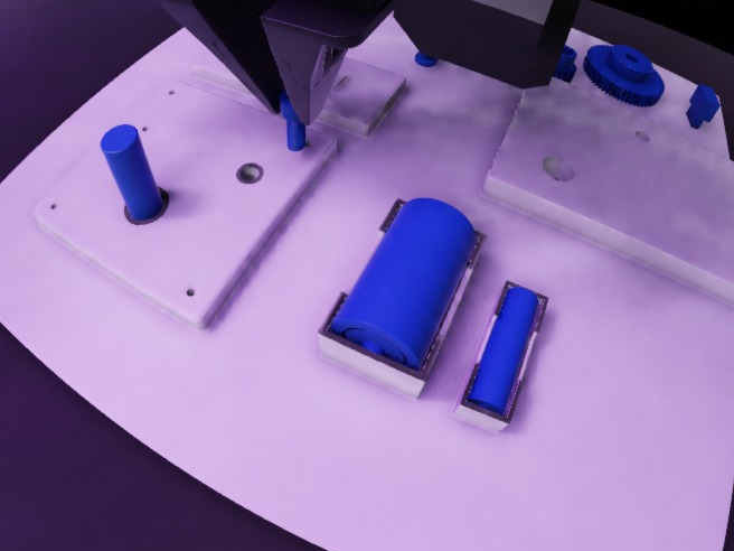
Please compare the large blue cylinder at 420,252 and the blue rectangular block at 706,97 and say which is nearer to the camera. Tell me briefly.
Pretty sure it's the large blue cylinder.
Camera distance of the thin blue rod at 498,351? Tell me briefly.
Roughly 16.5 cm.
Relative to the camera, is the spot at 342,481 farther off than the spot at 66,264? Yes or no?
No.
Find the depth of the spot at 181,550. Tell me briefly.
14.1 cm, roughly.
